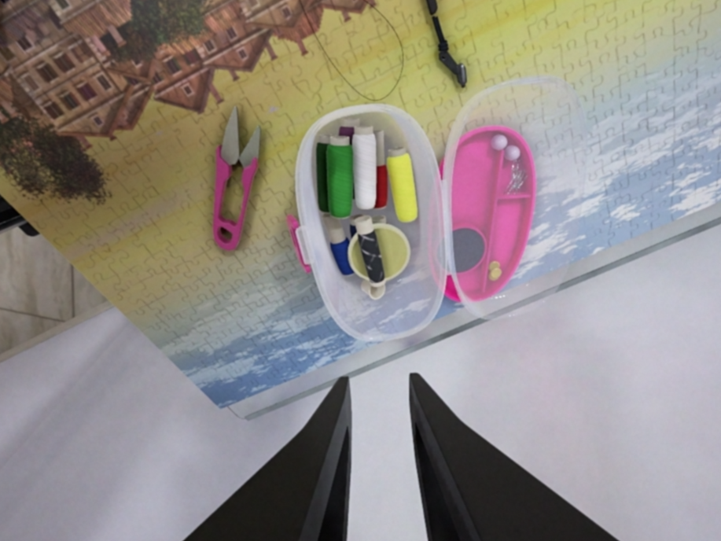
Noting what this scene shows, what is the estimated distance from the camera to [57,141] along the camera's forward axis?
0.770 ft

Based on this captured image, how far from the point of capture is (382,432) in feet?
0.912

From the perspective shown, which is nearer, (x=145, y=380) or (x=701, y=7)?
(x=701, y=7)

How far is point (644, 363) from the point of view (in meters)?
0.225

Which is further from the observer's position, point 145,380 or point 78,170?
point 145,380

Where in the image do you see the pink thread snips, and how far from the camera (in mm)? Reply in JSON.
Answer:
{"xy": [229, 146], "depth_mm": 235}

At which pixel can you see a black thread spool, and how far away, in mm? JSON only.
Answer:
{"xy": [365, 227], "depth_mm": 238}

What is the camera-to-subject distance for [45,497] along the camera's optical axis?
0.423 meters

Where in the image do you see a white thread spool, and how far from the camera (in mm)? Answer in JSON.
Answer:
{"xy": [366, 186], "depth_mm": 229}

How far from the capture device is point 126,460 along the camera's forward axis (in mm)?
409

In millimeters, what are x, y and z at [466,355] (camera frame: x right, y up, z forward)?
(95, -76, 302)

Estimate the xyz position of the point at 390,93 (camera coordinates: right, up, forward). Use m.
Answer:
(0.021, 0.116, 0.231)

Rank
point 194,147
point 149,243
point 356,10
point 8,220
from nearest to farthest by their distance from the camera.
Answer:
point 356,10
point 194,147
point 149,243
point 8,220

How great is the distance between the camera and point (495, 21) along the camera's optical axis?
0.215 metres

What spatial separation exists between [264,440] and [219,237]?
19.9 cm

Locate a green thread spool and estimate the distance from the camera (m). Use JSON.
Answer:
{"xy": [343, 153], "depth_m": 0.216}

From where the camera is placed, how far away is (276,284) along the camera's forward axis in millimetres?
291

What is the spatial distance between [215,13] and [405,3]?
0.111 metres

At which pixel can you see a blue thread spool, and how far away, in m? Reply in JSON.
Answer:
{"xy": [337, 231], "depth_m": 0.256}

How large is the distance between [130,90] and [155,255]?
0.367 ft

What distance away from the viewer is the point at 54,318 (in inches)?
46.28

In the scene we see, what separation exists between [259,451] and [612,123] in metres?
0.396

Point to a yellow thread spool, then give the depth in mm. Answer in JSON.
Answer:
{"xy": [400, 173], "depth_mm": 236}
